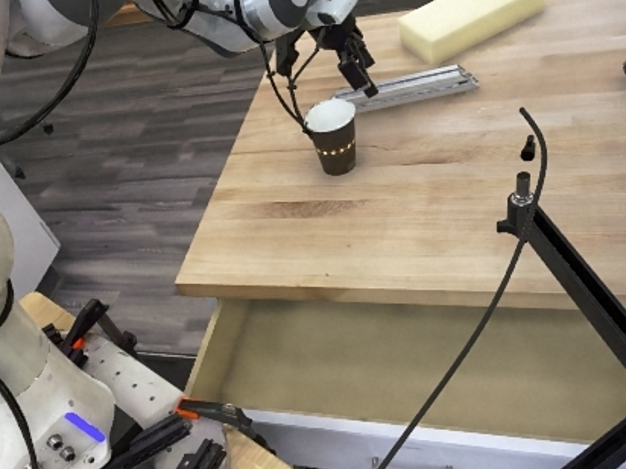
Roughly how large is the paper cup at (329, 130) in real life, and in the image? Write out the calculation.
Actual span: about 12.8 cm
Edges: (329, 98), (329, 174)
Span in pixels = 174 - 98 = 76 px
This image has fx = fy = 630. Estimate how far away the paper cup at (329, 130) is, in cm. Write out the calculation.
Depth = focal length * actual span / span in pixels = 630 * 12.8 / 76 = 106.1 cm
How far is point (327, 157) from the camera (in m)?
1.09
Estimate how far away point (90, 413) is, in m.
0.76
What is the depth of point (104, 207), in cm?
277.4
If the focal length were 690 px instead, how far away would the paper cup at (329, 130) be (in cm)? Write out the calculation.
Depth = focal length * actual span / span in pixels = 690 * 12.8 / 76 = 116.2 cm
